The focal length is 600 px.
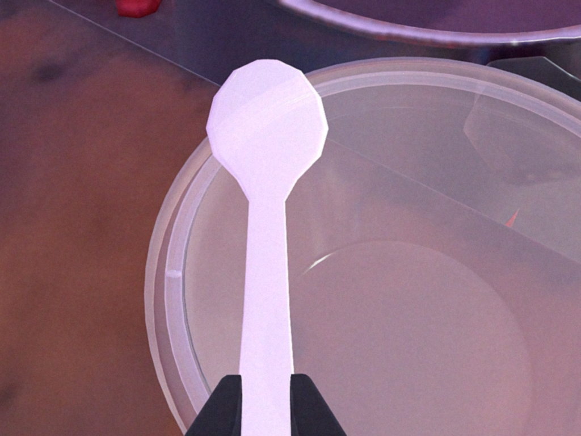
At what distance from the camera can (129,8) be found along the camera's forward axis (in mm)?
1379

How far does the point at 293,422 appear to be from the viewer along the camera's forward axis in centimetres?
9.2

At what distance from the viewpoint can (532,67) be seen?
291mm

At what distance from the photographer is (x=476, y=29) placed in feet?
1.354

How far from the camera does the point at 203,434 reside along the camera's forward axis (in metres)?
0.080

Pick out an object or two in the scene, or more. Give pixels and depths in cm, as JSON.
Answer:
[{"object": "clear plastic bowl", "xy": [203, 393], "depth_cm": 12.8}, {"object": "white plastic spoon", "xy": [281, 137], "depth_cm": 14.5}]

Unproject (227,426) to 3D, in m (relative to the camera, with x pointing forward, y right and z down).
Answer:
(0.083, -0.009, 0.029)

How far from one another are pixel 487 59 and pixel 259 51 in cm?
12.1

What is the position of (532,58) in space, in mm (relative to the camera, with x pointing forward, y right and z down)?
(297, 121, -79)

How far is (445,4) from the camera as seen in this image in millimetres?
427

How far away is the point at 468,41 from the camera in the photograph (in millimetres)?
280

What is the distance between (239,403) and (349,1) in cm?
37.9

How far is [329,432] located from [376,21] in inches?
9.39

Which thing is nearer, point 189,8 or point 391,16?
point 189,8

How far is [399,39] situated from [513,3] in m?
0.198

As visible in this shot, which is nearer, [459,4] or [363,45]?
[363,45]

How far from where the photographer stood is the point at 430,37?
28.0cm

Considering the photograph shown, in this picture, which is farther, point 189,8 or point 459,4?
point 459,4
